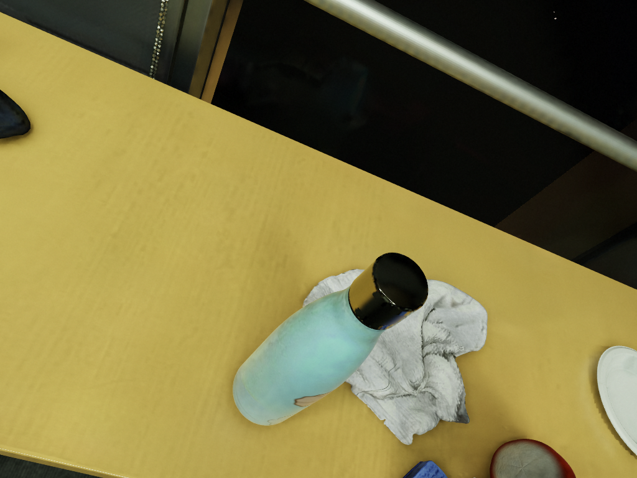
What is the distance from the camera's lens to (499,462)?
0.520m

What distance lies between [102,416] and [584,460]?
0.569 m

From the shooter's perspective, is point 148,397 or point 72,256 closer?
point 148,397

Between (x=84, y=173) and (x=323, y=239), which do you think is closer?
(x=84, y=173)

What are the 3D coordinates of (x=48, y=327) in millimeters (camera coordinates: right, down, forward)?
(-244, 80, 433)

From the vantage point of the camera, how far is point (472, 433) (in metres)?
0.558

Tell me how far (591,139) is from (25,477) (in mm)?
1200

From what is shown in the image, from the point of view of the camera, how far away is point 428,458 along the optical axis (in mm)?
519

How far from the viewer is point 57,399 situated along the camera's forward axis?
1.338ft

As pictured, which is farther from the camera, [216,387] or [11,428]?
[216,387]

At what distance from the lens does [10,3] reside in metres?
0.635

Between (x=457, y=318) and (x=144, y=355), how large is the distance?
37.2cm

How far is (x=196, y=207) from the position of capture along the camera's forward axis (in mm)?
560

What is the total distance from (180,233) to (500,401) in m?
0.439

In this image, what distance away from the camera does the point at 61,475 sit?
98.9 centimetres

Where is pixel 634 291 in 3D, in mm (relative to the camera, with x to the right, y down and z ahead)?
(552, 92, 837)

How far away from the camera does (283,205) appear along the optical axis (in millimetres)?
614
